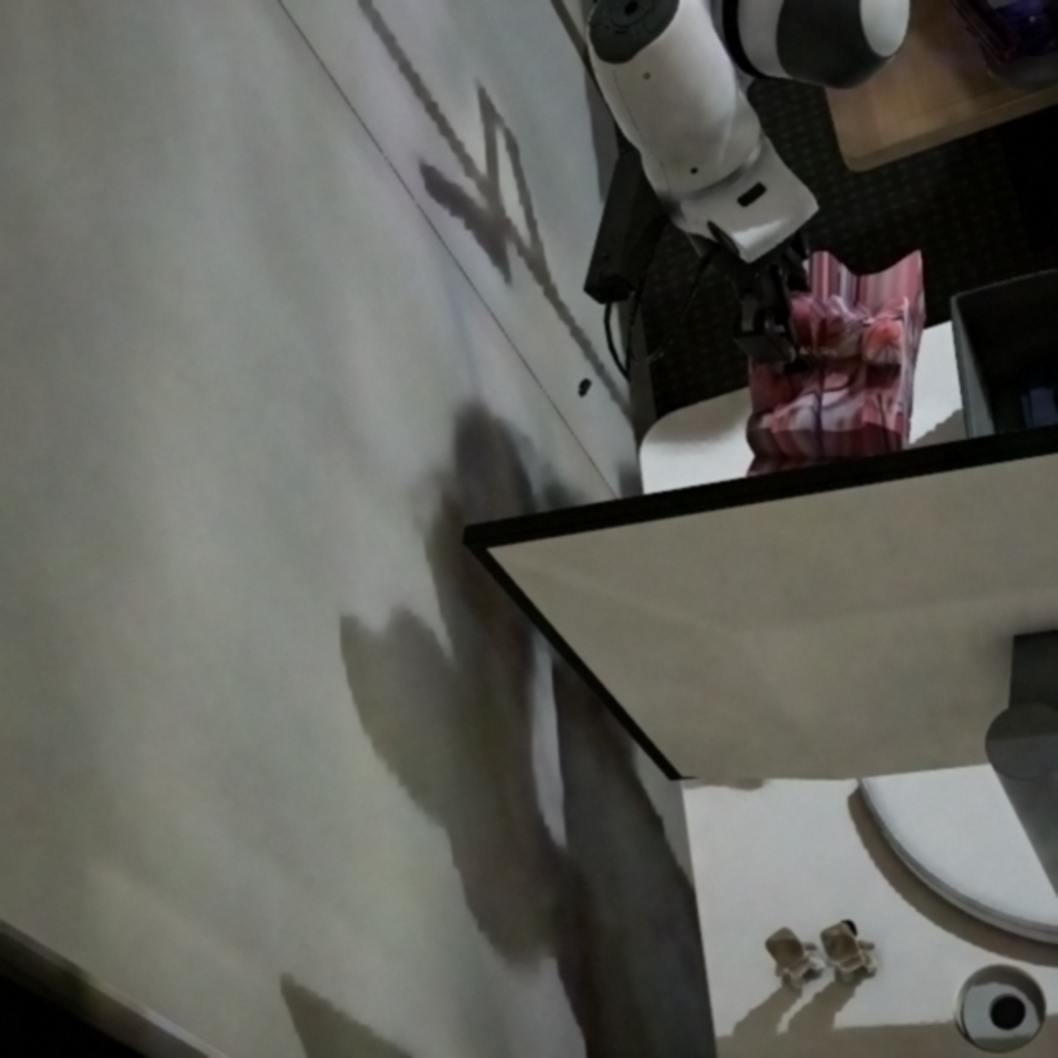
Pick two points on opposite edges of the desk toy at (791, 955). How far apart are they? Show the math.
Actual span: about 3.4 cm
Endpoints: (775, 968), (810, 942)
Apparent span = sqrt((810 - 775)^2 + (968 - 942)^2) = 44 px
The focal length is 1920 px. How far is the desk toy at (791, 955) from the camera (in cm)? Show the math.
Depth = focal length * actual span / apparent span = 1920 * 3.4 / 44 = 148.4 cm
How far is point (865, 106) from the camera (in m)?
2.04
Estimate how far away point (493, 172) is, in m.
2.44
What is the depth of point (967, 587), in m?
1.09
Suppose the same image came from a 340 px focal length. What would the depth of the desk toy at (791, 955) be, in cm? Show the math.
Depth = focal length * actual span / apparent span = 340 * 3.4 / 44 = 26.3 cm
